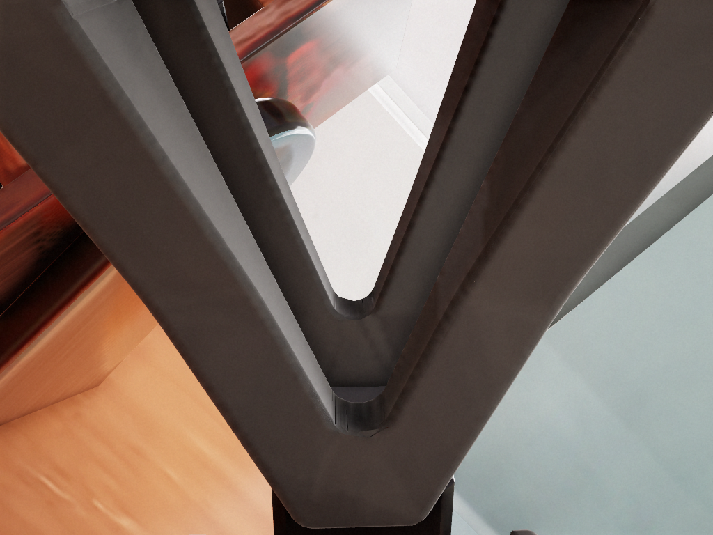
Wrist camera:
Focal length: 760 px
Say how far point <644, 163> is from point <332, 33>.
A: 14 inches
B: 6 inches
B: 6 inches
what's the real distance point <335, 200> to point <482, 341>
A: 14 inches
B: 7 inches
A: 14 inches
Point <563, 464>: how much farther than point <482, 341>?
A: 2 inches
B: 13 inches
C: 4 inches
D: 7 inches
B: 13 inches
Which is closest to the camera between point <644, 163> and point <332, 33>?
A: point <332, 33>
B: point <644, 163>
B: point <644, 163>
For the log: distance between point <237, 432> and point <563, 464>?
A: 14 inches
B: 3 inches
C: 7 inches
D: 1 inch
A: 14 inches
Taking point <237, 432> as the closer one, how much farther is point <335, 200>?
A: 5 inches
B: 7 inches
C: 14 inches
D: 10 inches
C: 14 inches
